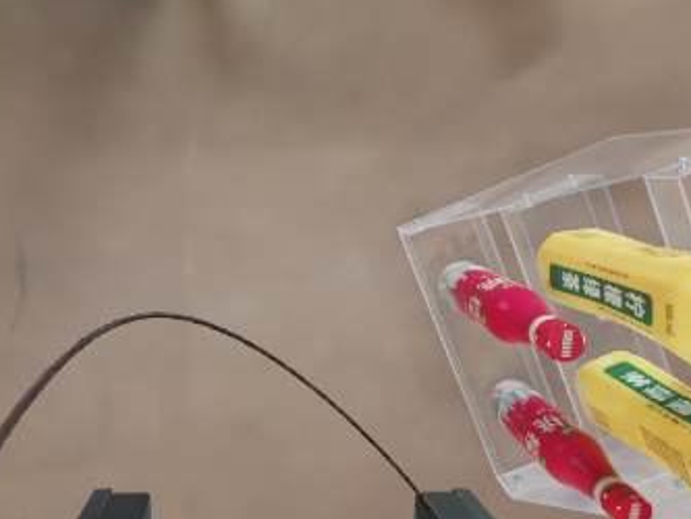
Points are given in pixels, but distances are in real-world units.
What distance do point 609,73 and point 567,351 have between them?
320 millimetres

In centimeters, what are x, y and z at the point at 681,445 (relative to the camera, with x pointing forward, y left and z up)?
(41.5, -22.1, -12.6)

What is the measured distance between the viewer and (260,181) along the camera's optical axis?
0.53 meters

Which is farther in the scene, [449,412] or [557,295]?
[449,412]

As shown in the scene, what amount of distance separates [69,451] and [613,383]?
0.53 meters

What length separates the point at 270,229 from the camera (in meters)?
0.54

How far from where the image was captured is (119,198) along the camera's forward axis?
50.2 cm

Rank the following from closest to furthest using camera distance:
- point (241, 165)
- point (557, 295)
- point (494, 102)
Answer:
point (557, 295) < point (241, 165) < point (494, 102)

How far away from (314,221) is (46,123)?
0.29 meters

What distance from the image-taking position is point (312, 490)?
23.53 inches

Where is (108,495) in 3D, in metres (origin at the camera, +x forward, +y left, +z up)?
(0.124, 0.060, -0.059)

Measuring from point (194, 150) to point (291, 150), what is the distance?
9.9 centimetres

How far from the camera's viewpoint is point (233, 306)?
54.4 cm

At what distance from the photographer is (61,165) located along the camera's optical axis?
485mm

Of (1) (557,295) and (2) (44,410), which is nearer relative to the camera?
(1) (557,295)

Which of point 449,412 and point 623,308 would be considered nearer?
point 623,308

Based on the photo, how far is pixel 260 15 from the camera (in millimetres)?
497

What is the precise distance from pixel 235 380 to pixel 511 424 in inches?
10.90

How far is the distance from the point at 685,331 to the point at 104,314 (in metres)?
0.48

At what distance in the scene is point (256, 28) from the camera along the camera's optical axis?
1.636ft

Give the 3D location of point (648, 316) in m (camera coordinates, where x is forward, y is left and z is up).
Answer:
(0.379, -0.185, -0.035)

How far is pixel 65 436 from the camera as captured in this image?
0.54 m

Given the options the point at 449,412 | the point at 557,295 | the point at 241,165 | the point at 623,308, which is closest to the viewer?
the point at 623,308
